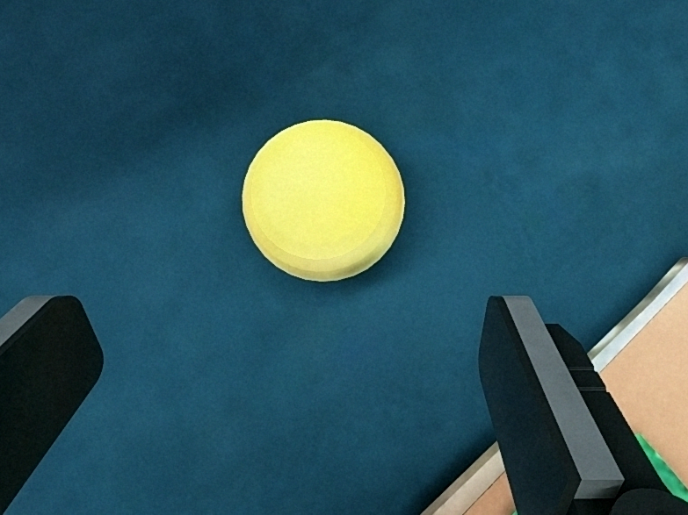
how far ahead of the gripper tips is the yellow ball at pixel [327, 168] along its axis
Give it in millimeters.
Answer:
37
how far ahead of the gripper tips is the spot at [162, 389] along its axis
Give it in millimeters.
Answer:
36
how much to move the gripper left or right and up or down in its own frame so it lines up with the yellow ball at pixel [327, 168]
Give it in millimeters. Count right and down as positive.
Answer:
[5, -19]
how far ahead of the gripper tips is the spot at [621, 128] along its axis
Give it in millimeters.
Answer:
94
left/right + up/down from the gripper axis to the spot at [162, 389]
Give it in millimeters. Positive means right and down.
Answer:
[-61, 68]
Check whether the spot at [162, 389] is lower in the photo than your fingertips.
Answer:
yes
